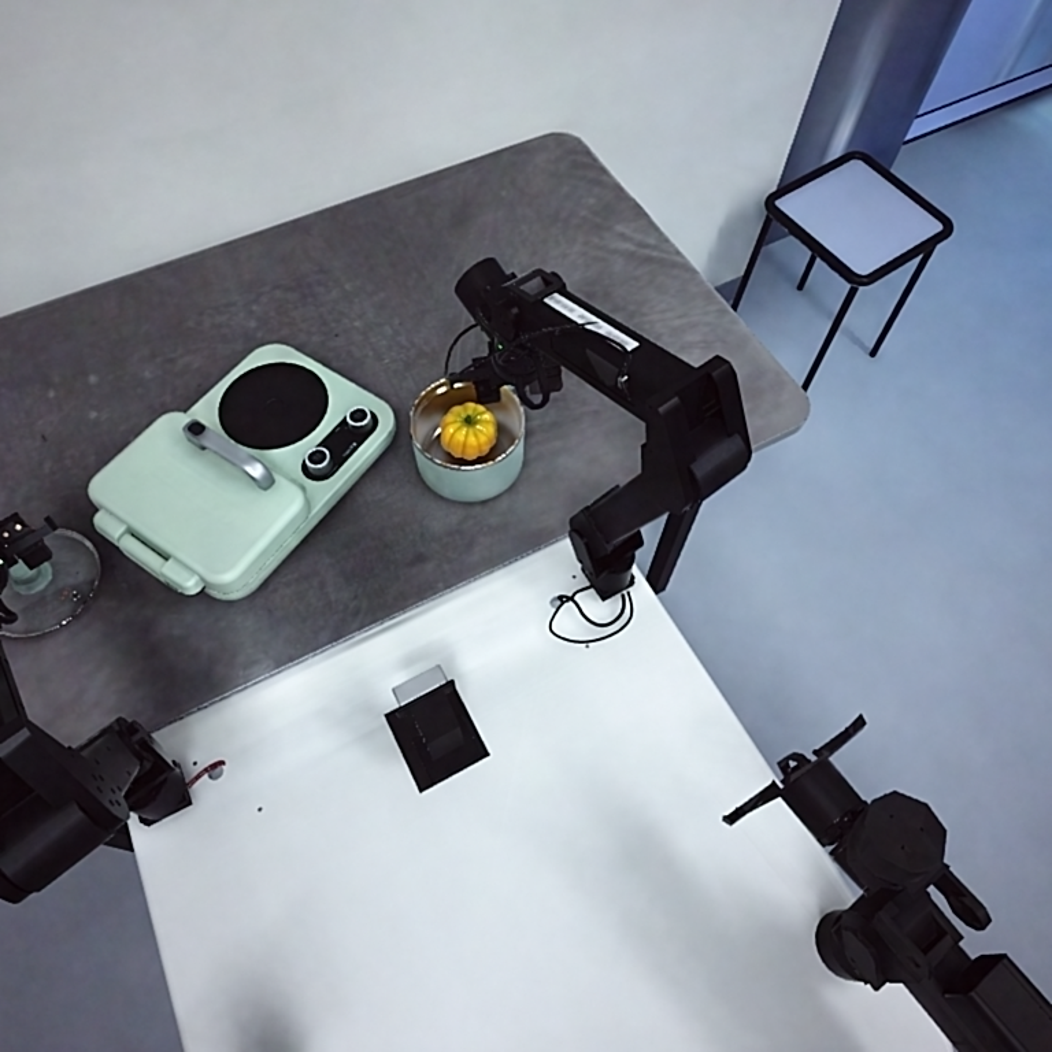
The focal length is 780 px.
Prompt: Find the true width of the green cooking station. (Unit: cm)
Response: 24.6 cm

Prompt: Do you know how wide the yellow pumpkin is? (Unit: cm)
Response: 7.8 cm

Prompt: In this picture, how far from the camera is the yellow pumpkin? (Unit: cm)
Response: 109.7 cm

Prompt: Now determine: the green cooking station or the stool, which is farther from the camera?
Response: the stool

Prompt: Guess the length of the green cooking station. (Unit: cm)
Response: 37.9 cm

